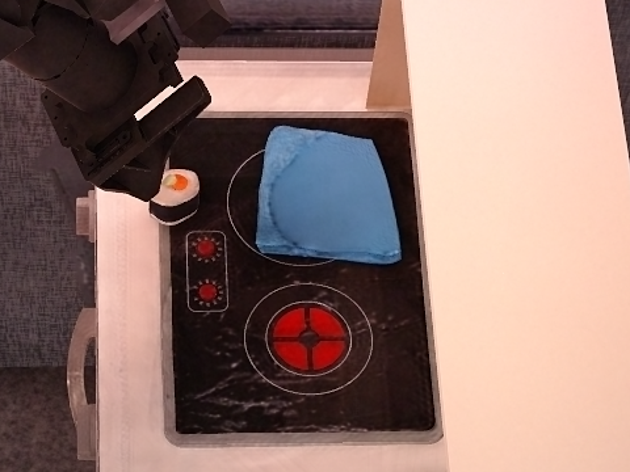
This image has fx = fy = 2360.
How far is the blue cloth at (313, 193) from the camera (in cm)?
173.9
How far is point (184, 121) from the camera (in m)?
1.571
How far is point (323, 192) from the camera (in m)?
1.733
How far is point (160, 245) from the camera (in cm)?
170.9
